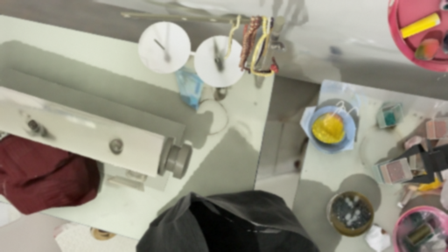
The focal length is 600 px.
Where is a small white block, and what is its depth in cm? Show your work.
Location: (382, 237)
Endpoints: (368, 231), (389, 246)
Span in the image = √((389 − 368)² + (246 − 231)²) = 26 px
Real span ≈ 6.5 cm
Depth = focal length × real span / span in the image = 600 × 6.5 / 26 = 150.0 cm
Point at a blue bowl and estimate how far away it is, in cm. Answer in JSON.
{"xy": [349, 144], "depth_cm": 147.9}
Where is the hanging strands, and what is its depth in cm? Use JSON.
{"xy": [248, 47], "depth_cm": 108.4}
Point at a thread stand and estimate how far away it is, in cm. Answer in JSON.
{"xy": [155, 49], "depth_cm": 145.3}
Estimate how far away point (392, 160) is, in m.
1.407
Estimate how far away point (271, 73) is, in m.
1.239
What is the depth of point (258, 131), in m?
1.518
